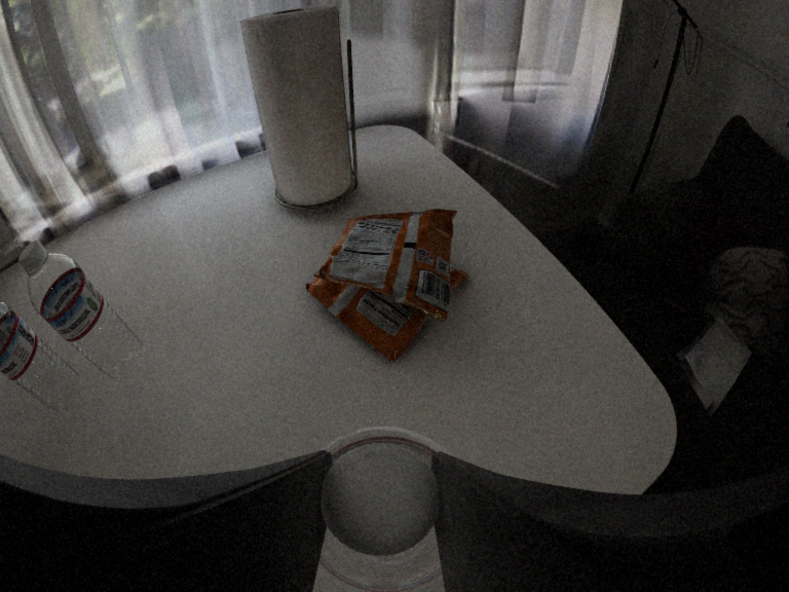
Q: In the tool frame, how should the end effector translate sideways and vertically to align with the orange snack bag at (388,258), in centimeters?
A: Left: 0.1 centimeters and down: 2.4 centimeters.
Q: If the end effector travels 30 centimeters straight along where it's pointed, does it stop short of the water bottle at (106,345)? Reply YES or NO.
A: NO.
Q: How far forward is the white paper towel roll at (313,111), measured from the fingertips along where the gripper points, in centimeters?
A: Approx. 38.4 centimeters.
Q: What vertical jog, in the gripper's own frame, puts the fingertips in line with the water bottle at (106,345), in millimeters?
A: Down: 77 millimeters.
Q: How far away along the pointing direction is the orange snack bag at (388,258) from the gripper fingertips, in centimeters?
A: Approx. 26.6 centimeters.
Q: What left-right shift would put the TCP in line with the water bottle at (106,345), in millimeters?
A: Left: 292 millimeters.
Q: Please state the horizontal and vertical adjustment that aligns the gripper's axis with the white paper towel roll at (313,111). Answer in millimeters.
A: Left: 97 millimeters and up: 137 millimeters.
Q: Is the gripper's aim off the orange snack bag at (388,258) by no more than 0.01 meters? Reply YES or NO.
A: NO.
